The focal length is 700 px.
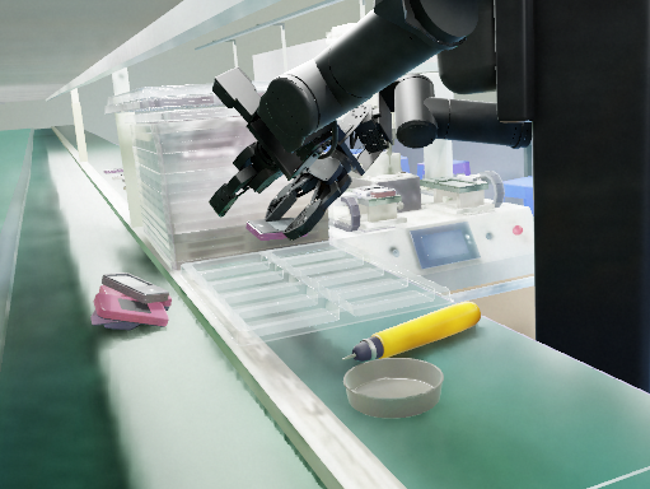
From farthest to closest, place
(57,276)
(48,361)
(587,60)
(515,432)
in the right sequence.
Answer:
(57,276)
(48,361)
(587,60)
(515,432)

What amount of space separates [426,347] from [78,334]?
56.1 cm

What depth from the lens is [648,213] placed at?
860 millimetres

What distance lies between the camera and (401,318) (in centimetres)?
99.7

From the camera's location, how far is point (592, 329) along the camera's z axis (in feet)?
3.088

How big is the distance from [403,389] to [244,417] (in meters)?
0.179

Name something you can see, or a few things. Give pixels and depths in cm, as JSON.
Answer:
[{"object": "stacked tray", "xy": [191, 234], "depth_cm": 134.0}, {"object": "phone housing", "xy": [271, 232], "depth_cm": 122.8}, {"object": "grey round dish", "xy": [374, 392], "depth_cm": 76.4}, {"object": "empty clear tray", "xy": [227, 290], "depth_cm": 118.8}]

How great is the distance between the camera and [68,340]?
108.4cm

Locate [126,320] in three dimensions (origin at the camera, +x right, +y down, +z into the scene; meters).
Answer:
(-0.300, 0.114, 1.070)

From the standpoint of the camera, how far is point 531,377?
77.6 centimetres

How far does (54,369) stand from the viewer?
96.9 centimetres

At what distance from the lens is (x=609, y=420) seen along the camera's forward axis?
0.669 m

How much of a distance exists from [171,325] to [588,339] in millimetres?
624

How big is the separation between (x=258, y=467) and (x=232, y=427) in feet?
0.311

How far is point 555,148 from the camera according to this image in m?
0.925

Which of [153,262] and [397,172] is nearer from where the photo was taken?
[153,262]

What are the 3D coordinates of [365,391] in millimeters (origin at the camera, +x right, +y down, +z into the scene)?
(45, 160, 769)

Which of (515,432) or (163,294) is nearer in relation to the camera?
(515,432)
